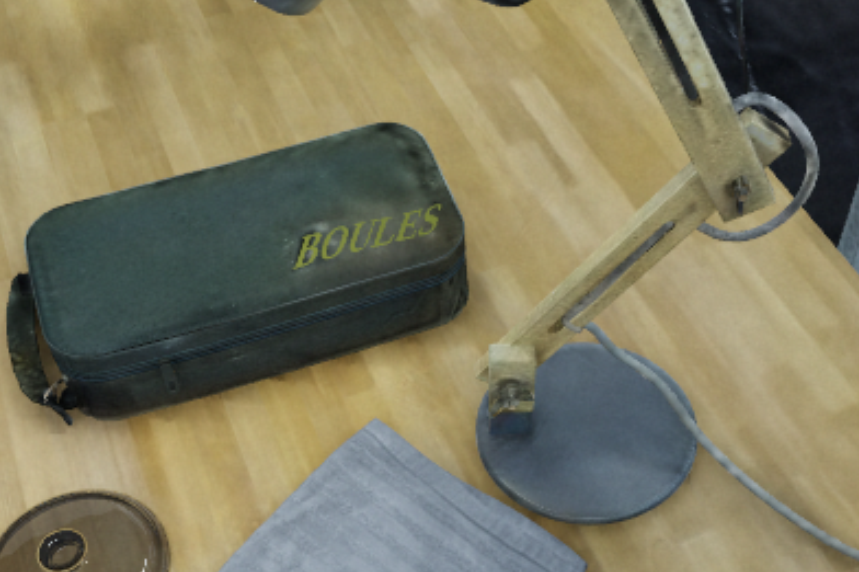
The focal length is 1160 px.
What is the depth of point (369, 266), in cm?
79.7
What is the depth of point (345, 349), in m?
0.84
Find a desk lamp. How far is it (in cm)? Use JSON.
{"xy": [597, 437], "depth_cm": 78.4}
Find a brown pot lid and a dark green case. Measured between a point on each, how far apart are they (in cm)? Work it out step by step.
Brown pot lid: pixel (93, 538), depth ≈ 74.5 cm
Dark green case: pixel (235, 299), depth ≈ 78.7 cm
Gap in the image plane ≈ 18.0 cm
Depth gap = 78.7 − 74.5 = 4.2 cm
Distance = √(gap in the image plane² + depth gap²) = √(18.0² + 4.2²) = 18.5 cm
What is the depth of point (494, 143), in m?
0.98
